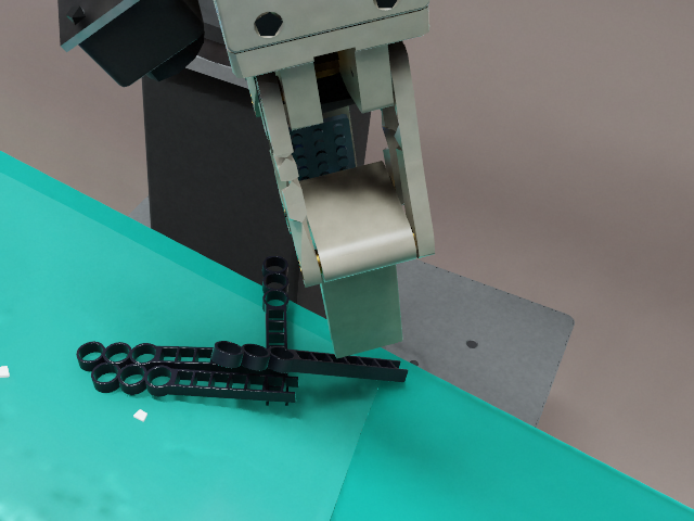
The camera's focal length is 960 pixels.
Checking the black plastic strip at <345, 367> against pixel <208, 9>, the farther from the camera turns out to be pixel <208, 9>.
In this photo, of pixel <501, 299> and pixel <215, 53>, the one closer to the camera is pixel <215, 53>.
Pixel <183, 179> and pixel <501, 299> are 47.9 cm apart.
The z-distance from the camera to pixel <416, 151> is 20.9 cm.
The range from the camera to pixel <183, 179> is 65.1 cm.
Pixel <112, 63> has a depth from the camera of 20.9 cm.
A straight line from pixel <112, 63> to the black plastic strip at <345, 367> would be 14.5 cm long.
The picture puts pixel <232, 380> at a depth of 31.9 cm.
